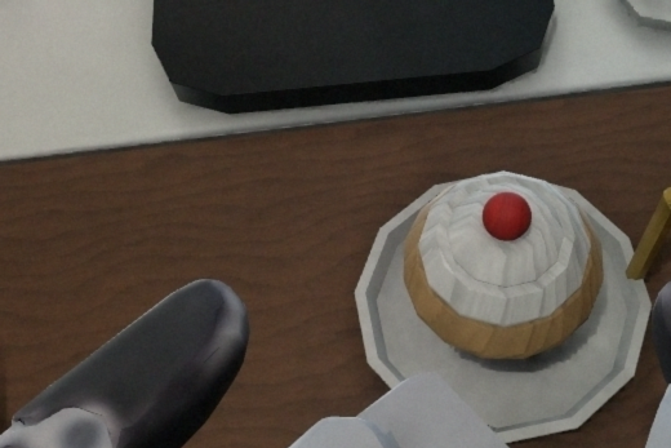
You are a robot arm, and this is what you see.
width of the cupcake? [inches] Around 1.8 inches across.
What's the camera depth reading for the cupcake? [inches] It's about 8.3 inches away.
